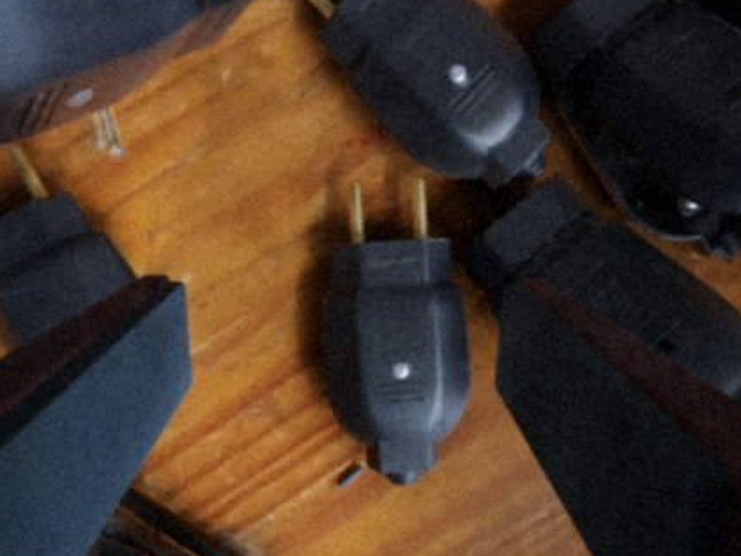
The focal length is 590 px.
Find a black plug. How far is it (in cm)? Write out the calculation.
Position in the image: (397, 363)
Opposite edges: (390, 241), (403, 485)
Apparent span = sqrt((403 - 390)^2 + (485 - 241)^2) = 244 px
Actual span ≈ 7.3 cm
Depth = focal length * actual span / apparent span = 590 * 7.3 / 244 = 17.7 cm
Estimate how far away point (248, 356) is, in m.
0.190
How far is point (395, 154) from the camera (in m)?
0.186
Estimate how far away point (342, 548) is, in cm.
19.7
